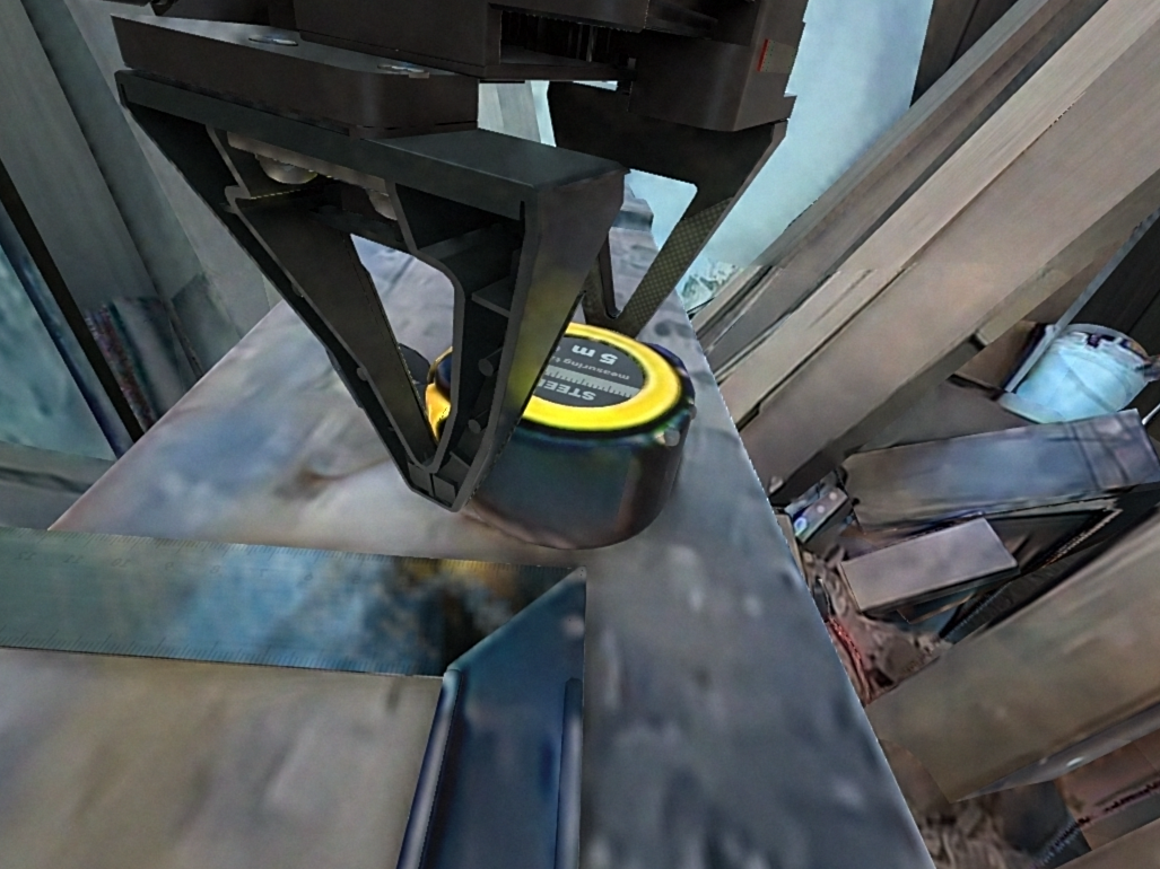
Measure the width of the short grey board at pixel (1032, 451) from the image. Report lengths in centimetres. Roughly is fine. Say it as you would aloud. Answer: thirteen centimetres
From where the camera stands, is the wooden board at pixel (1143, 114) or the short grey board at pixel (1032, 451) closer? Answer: the wooden board
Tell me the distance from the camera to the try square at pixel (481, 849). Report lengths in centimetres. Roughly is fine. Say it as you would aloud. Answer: eight centimetres
